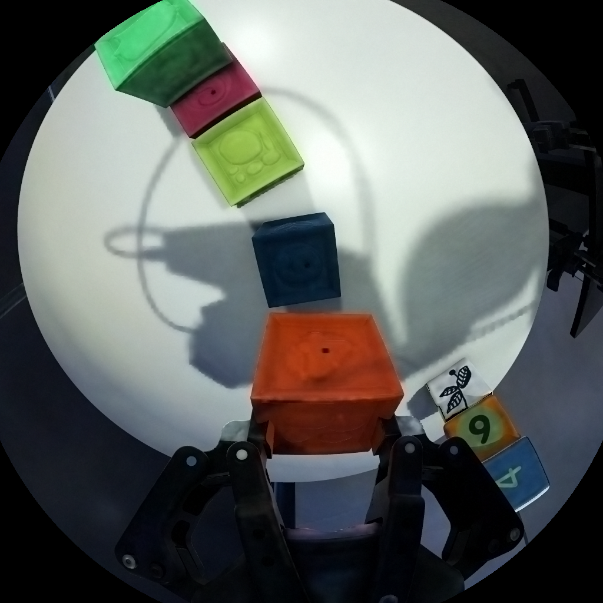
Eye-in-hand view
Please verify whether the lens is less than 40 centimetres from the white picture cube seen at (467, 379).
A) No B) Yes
B
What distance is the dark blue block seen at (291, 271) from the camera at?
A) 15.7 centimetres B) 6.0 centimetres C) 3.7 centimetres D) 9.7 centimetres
A
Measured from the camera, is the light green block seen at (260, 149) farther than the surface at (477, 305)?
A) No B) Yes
A
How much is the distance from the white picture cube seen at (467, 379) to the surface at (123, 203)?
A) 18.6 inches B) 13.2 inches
A
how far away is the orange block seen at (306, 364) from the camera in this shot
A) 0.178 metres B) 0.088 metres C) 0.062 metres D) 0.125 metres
B
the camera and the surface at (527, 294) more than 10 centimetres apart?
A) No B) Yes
B
